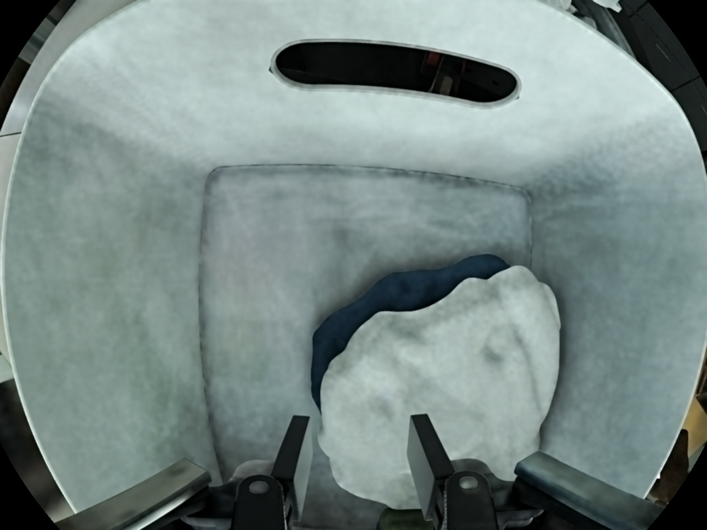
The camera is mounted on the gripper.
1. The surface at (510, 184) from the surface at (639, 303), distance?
about 5.4 in
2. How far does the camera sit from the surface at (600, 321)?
about 4.6 in
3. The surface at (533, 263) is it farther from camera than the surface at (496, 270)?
yes
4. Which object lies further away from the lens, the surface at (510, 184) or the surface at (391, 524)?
the surface at (510, 184)
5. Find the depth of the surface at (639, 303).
about 3.4 in
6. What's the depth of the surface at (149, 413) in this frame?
about 4.6 in
